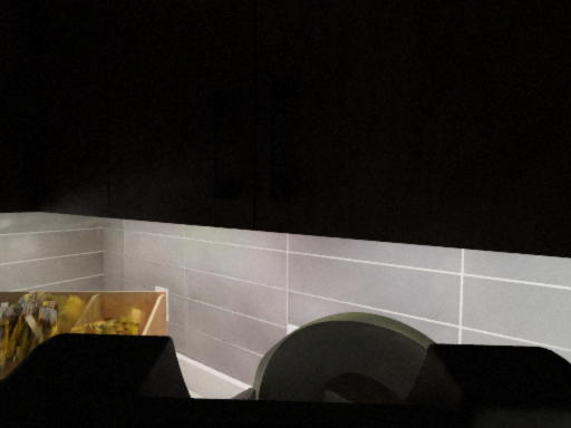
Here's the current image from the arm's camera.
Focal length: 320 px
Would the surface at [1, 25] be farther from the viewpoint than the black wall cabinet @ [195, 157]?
yes
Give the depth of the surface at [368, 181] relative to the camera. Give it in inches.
14.0 inches
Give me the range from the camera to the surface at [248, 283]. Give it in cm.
91.9 centimeters
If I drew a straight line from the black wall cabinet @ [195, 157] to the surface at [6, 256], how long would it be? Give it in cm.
108.1 centimeters
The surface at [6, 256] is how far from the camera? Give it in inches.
44.6 inches
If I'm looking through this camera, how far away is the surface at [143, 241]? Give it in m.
1.223 meters
